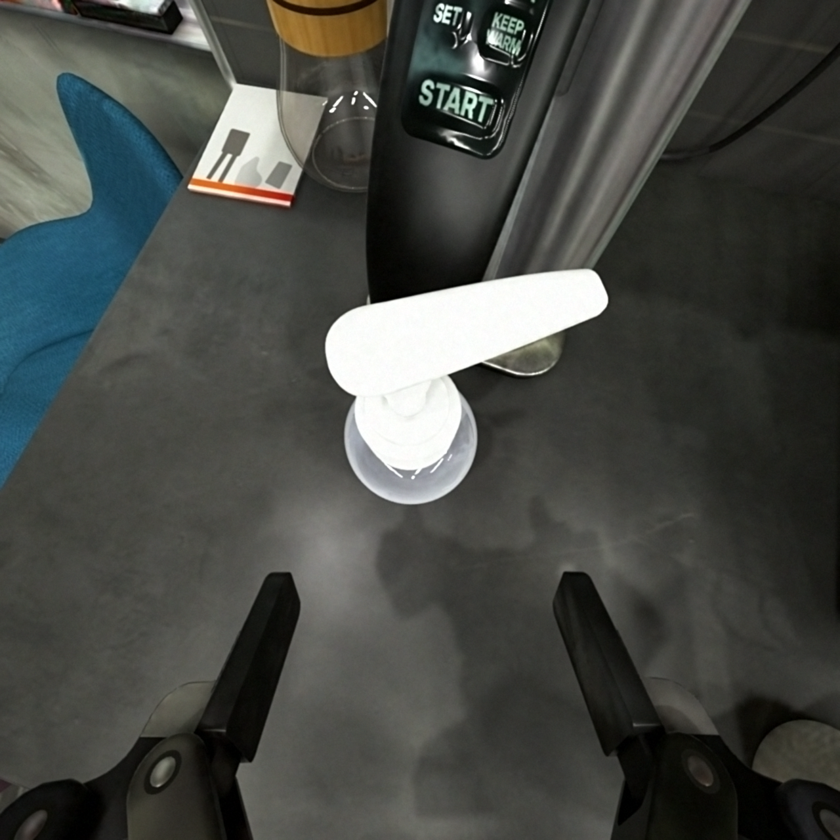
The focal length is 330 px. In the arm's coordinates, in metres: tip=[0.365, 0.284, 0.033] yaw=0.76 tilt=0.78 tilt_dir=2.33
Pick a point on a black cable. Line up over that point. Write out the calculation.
Black cable: at (744, 130)
Where the gripper would land: (422, 526)
Error right in the image ≈ 0.255 m
Error up in the image ≈ 0.304 m
Image right, in the arm's axes = (cos(yaw), sin(yaw)) = (cos(0.76), sin(0.76)) = (0.725, 0.689)
Image up, in the arm's axes = (-sin(yaw), cos(yaw)) = (-0.689, 0.725)
Move = error right * image right + error up * image up = 0.255 * (0.725, 0.689) + 0.304 * (-0.689, 0.725) = (-0.025, 0.396) m
New position = tip + move = (0.365, 0.284) + (-0.025, 0.396) = (0.340, 0.680) m
Length of the move = sqrt((-0.025)^2 + 0.396^2) = 0.397 m
Lined up before the move (within 0.02 m)? 0.397 >= 0.02, so no
